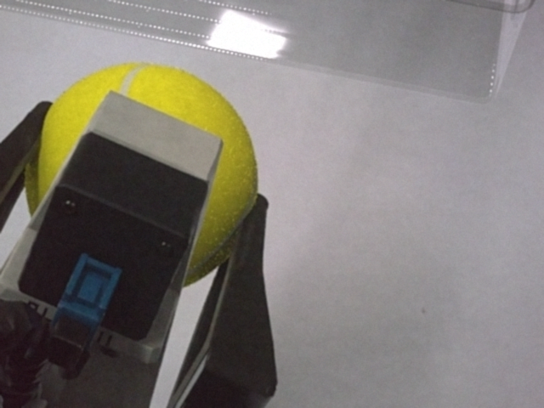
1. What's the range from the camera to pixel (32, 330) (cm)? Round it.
roughly 32 cm
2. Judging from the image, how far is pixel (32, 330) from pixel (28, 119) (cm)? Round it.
roughly 16 cm
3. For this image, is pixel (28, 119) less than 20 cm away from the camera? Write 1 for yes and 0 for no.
0
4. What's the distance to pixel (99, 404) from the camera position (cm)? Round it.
roughly 40 cm
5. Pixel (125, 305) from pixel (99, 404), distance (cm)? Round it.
roughly 5 cm
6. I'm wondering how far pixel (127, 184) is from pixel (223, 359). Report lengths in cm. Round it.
roughly 9 cm
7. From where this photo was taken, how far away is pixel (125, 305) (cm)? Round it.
roughly 36 cm
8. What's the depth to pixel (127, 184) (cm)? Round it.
roughly 36 cm
